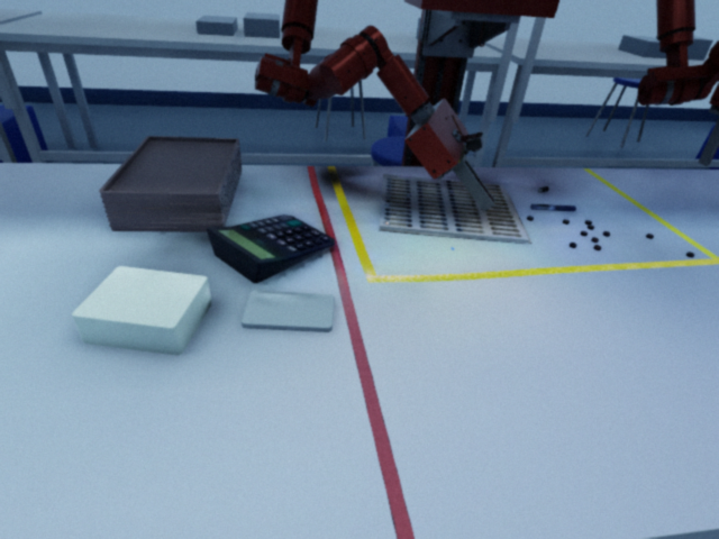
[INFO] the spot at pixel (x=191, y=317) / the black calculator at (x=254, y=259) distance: 10.6 cm
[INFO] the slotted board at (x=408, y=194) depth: 80.1 cm
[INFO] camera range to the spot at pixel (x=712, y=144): 82.4 cm
